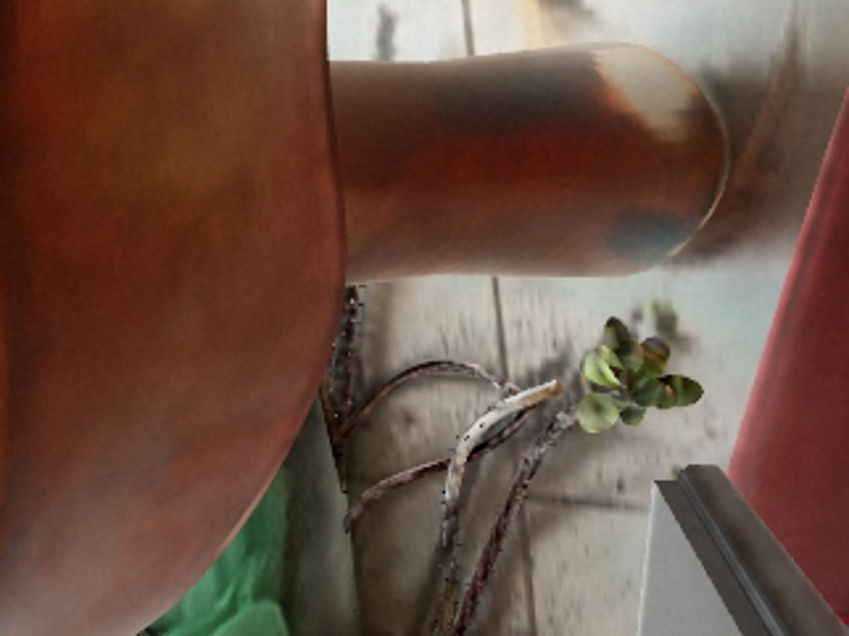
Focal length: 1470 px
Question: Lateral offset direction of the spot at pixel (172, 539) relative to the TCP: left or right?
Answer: Left

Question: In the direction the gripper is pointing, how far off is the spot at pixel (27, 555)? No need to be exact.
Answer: Around 16 cm

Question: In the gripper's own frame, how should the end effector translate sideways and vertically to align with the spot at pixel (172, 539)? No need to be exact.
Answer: 2 cm left; 14 cm down

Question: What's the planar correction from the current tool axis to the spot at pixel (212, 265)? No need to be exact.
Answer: 1 cm left; 4 cm down

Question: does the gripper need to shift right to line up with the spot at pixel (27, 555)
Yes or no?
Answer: No

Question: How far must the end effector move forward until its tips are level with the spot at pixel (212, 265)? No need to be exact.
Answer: Around 21 cm

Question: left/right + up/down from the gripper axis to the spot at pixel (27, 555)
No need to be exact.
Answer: 4 cm left; 9 cm down

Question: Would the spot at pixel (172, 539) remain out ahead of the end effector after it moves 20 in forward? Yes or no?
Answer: No

